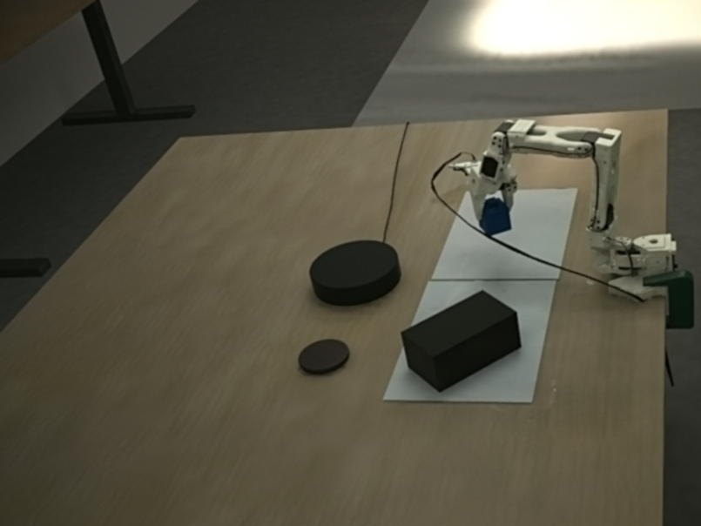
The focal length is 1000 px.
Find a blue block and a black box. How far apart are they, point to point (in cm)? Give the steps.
Blue block: pixel (495, 222), depth: about 160.2 cm
Black box: pixel (437, 339), depth: about 139.4 cm
Offset across the image: about 19.6 cm
Depth offset = 160.2 - 139.4 = 20.8 cm
Straight-line distance = sqrt(offset across the image^2 + depth offset^2) = sqrt(19.6^2 + 20.8^2) = 28.6 cm
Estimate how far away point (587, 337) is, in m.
1.457
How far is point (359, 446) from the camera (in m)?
1.330
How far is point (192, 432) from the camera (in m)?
1.406
